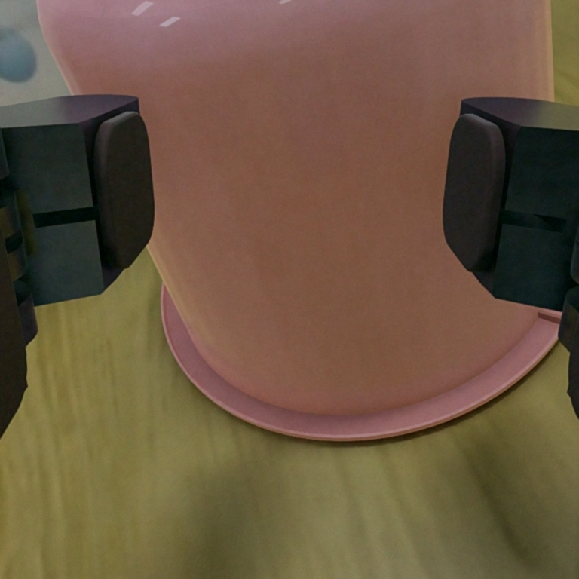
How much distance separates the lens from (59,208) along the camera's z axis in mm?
108

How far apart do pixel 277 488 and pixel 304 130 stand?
0.478 ft

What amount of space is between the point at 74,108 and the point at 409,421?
0.170m

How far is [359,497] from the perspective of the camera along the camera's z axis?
0.739 feet

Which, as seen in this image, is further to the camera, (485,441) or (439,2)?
(485,441)

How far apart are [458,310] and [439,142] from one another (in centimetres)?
6.9

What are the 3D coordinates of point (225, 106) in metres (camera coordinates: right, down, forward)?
(-0.016, -0.046, 0.150)

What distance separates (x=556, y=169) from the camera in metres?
0.103

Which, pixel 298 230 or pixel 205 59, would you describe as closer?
pixel 205 59

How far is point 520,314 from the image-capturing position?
0.234m

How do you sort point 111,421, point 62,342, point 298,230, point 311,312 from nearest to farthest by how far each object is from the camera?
point 298,230 → point 311,312 → point 111,421 → point 62,342

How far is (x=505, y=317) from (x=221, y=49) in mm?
147

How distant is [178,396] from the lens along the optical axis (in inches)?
10.93

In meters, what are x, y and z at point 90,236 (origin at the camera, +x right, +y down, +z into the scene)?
(-0.037, -0.010, 0.112)

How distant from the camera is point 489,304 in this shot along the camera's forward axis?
21.6cm

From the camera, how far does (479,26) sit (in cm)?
15.1

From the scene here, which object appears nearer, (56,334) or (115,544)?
(115,544)

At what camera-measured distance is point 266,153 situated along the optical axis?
0.158m

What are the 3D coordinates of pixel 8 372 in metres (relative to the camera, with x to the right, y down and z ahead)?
(-0.036, 0.011, 0.076)

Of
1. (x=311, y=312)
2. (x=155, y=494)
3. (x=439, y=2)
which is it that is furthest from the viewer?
(x=155, y=494)

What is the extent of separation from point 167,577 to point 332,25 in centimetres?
19.9

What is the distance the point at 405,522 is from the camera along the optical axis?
0.215m
